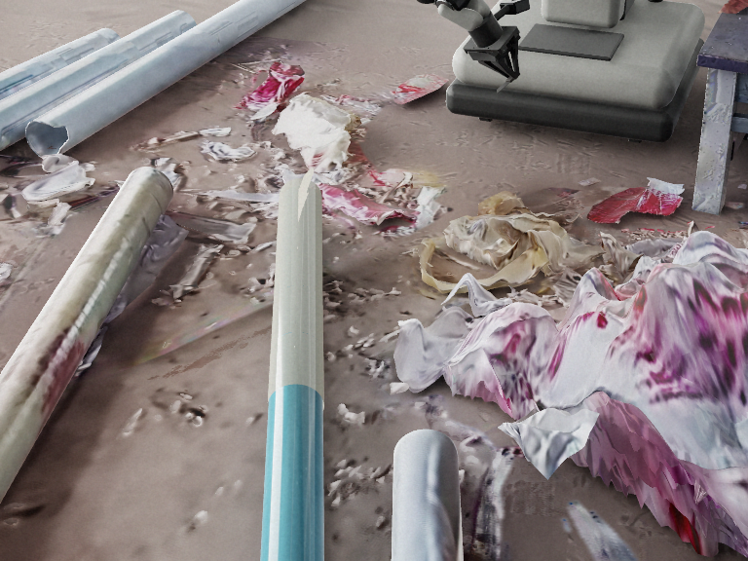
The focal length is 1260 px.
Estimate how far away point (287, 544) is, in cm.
155.9
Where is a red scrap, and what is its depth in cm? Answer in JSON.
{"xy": [656, 201], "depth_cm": 244.6}
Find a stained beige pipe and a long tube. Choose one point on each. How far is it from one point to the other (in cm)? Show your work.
Stained beige pipe: at (66, 315), depth ≈ 198.8 cm
Long tube: at (300, 208), depth ≈ 225.9 cm
Offset in the image plane ≈ 39.7 cm
Depth offset = 225.9 - 198.8 = 27.1 cm
Straight-line distance = √(offset in the image plane² + depth offset²) = √(39.7² + 27.1²) = 48.1 cm
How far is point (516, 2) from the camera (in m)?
2.382
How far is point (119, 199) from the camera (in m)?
2.317
